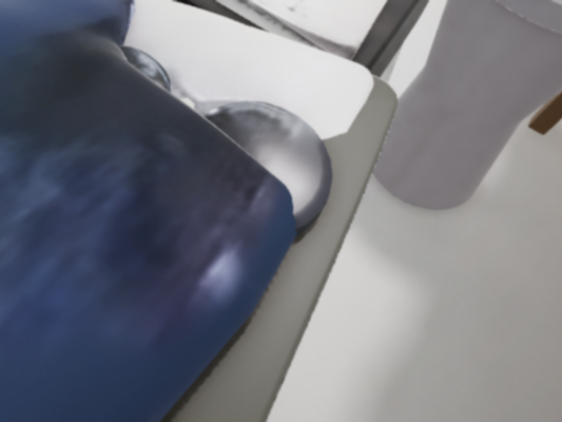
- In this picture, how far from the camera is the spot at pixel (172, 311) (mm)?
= 164
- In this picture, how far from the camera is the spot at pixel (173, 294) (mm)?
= 166
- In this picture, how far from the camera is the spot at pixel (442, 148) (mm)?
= 687
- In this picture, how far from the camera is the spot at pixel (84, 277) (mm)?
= 155
